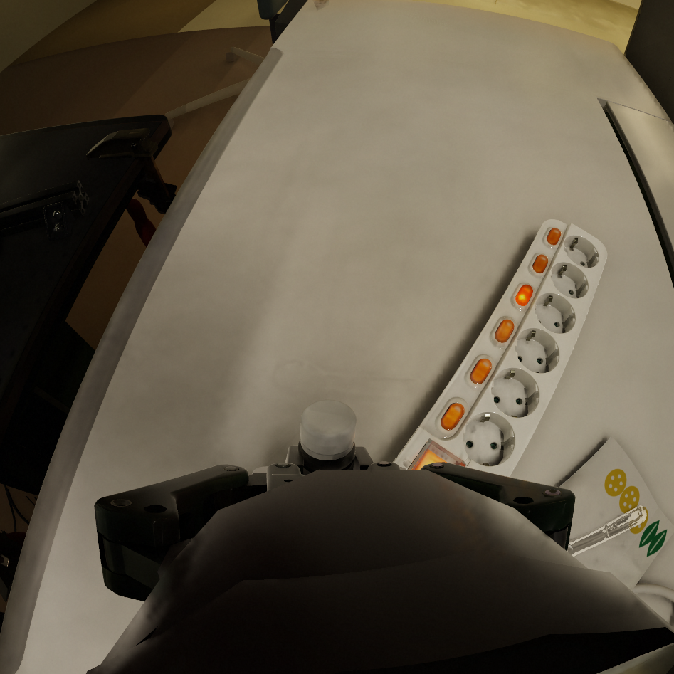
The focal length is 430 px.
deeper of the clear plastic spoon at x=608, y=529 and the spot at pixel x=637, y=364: spot at pixel x=637, y=364
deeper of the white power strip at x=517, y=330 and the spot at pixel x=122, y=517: white power strip at x=517, y=330
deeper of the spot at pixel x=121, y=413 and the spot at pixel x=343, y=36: spot at pixel x=343, y=36
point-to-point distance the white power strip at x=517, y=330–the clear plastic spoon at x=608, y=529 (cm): 18
